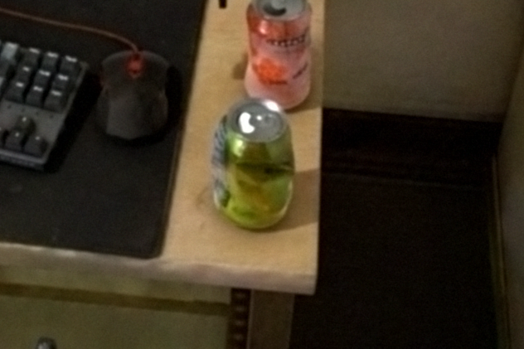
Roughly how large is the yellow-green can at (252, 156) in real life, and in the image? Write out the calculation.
True size ≈ 12.4 cm
Opposite edges: (252, 96), (252, 227)
Apparent size = 227 - 96 = 131 px
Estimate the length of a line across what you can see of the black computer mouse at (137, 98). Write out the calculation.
True size ≈ 6.6 cm
Opposite edges: (99, 96), (167, 100)
Apparent size = sqrt((167 - 99)^2 + (100 - 96)^2) = 68 px
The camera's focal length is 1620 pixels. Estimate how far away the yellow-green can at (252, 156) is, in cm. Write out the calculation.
Distance = focal length * true size / apparent size = 1620 * 12.4 / 131 = 153.3 cm
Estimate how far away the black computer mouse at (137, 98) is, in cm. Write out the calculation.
Distance = focal length * true size / apparent size = 1620 * 6.6 / 68 = 157.2 cm
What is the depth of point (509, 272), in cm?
232.2
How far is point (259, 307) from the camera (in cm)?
172.2
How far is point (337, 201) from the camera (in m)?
2.541
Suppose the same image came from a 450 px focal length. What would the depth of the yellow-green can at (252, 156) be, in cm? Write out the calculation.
Distance = focal length * true size / apparent size = 450 * 12.4 / 131 = 42.6 cm
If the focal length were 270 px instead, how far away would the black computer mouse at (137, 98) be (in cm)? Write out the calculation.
Distance = focal length * true size / apparent size = 270 * 6.6 / 68 = 26.2 cm
